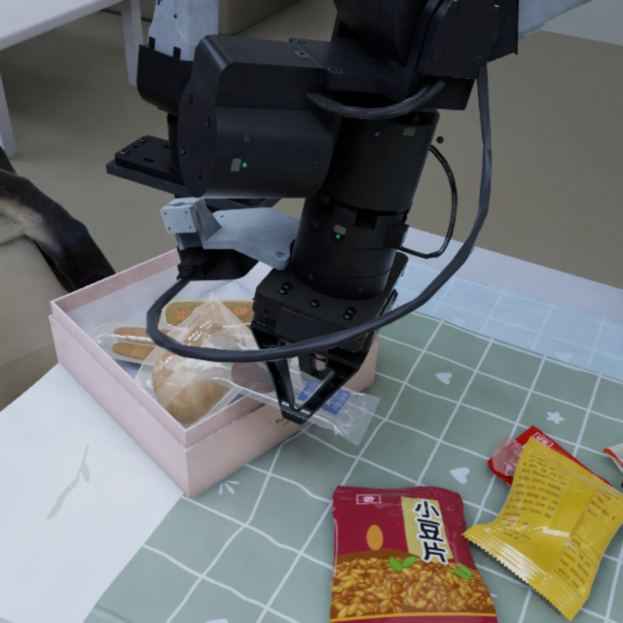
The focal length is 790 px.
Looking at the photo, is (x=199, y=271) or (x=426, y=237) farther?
(x=426, y=237)

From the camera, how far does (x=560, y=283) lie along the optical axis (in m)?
0.815

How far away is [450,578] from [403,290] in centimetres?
33.7

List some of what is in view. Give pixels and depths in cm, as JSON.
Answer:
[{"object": "yellow snack packet", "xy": [573, 512], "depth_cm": 52.8}]

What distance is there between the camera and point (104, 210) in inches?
91.88

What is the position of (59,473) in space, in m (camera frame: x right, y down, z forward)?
(-0.189, 0.122, 0.592)

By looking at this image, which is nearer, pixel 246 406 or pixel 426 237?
pixel 246 406

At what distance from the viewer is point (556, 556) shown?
1.703 ft

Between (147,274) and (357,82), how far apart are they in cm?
38.9

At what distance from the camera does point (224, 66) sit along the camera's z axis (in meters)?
0.338

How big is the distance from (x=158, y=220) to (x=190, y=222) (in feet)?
6.266

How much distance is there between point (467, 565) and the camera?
0.531 metres

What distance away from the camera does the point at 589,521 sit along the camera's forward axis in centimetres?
53.0

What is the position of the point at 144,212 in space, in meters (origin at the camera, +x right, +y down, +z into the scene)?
(-0.494, -0.292, 2.334)

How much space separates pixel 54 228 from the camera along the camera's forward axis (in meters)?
1.011

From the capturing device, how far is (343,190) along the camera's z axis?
402mm

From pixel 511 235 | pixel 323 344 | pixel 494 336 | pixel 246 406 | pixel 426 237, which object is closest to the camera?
pixel 323 344

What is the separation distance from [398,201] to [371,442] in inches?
10.73
